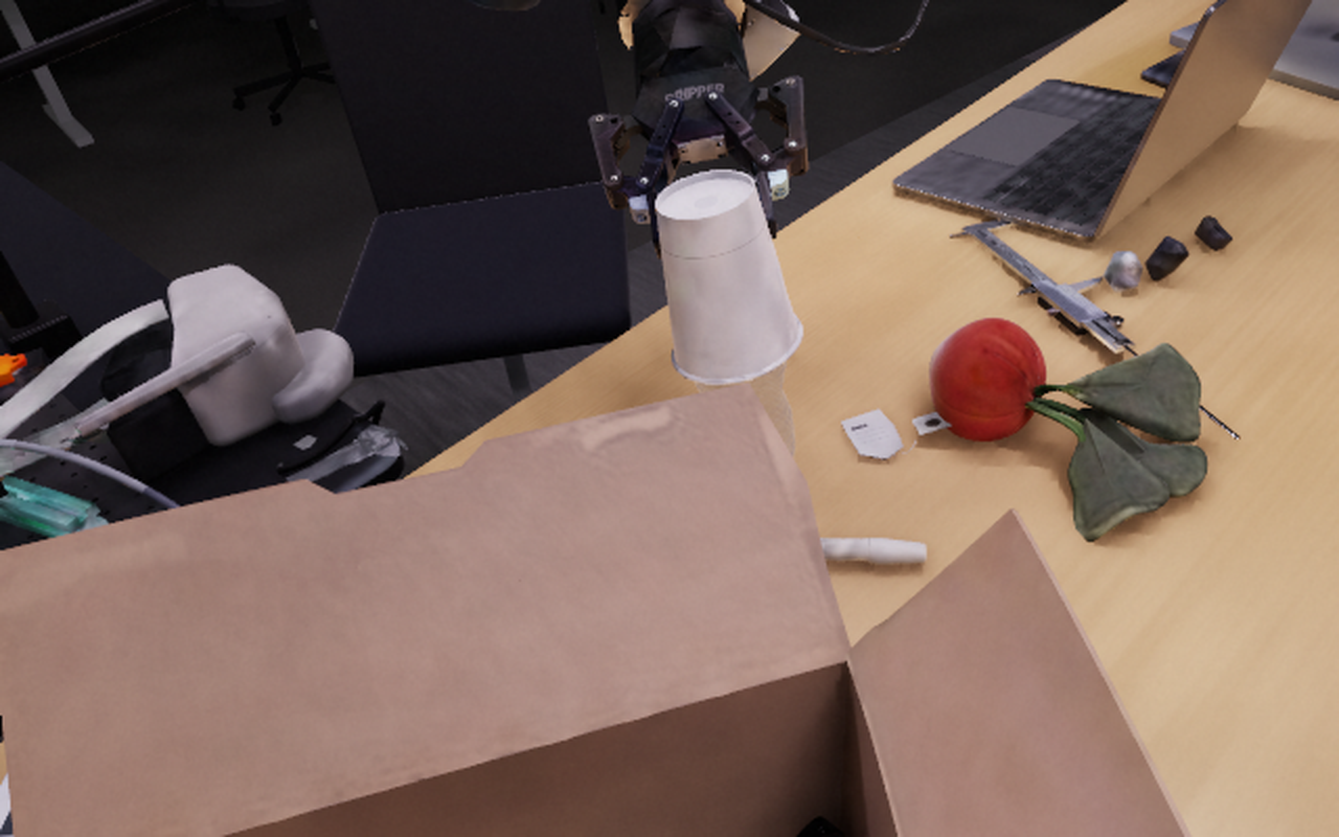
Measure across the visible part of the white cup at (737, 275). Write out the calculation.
Actual size ≈ 7.0 cm
Edge pixels: (665, 283), (780, 271)
Size in pixels = √((780 - 665)² + (283 - 271)²) = 116 px
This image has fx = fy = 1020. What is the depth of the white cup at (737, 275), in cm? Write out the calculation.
Distance from the camera = focal length × actual size / size in pixels = 1020 × 7.0 / 116 = 61.6 cm
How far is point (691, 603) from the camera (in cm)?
30.9
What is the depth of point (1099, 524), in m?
0.633
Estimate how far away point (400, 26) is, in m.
1.639
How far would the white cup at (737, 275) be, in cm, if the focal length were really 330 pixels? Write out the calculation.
Distance from the camera = focal length × actual size / size in pixels = 330 × 7.0 / 116 = 19.9 cm
